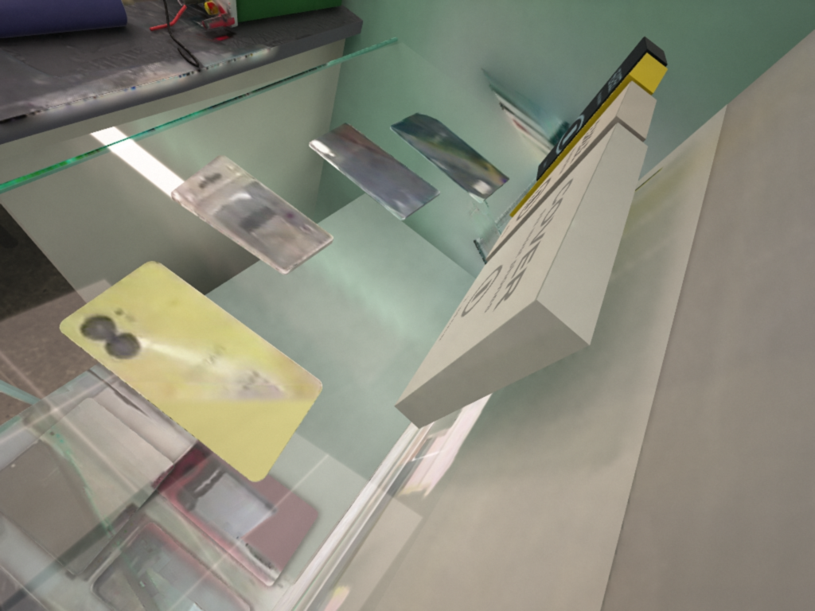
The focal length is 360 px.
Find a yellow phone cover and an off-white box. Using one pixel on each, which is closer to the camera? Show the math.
Yellow phone cover: at (167, 341), depth ≈ 25.5 cm
Off-white box: at (528, 290), depth ≈ 16.2 cm
Compare the depths: 16.2 < 25.5
Answer: off-white box
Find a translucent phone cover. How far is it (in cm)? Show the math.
Position in the image: (283, 234)
Opposite edges: (194, 174), (308, 259)
Apparent span = √((308 - 194)² + (259 - 174)²) = 142 px
Real span ≈ 13.2 cm
Distance = focal length × real span / apparent span = 360 × 13.2 / 142 = 33.5 cm
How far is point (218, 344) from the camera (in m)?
0.266
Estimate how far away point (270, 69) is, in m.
0.540
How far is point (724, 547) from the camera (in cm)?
9.6
